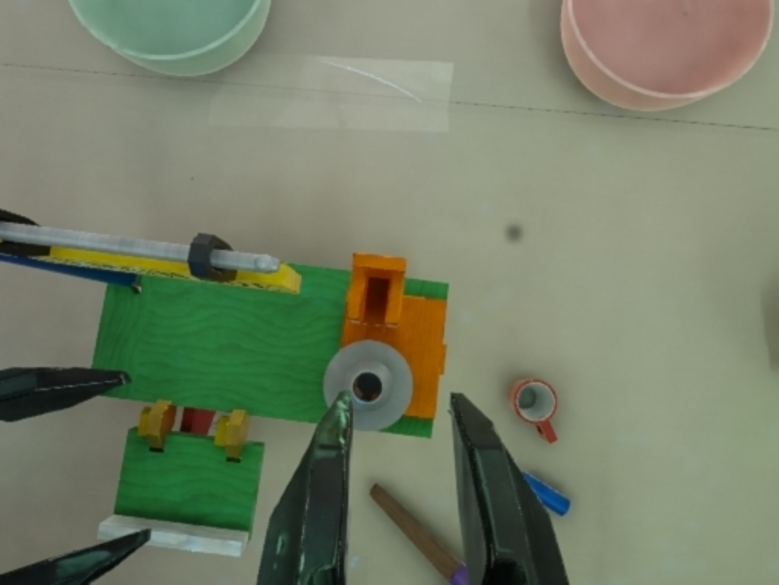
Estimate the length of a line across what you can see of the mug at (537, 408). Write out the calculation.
Real size ≈ 2.7 cm
Endpoints: (525, 421), (555, 392)
Size in pixels = √((555 - 525)² + (421 - 392)²) = 42 px
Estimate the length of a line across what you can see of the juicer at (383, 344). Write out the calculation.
Real size ≈ 5.5 cm
Endpoints: (342, 336), (445, 357)
Size in pixels = √((445 - 342)² + (357 - 336)²) = 105 px
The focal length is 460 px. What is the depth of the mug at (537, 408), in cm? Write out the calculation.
Distance = focal length × real size / size in pixels = 460 × 2.7 / 42 = 29.6 cm
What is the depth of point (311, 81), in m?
0.343
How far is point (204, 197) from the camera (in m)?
0.334
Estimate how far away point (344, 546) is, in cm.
8.9
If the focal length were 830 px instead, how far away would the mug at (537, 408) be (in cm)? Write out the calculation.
Distance = focal length × real size / size in pixels = 830 × 2.7 / 42 = 53.4 cm
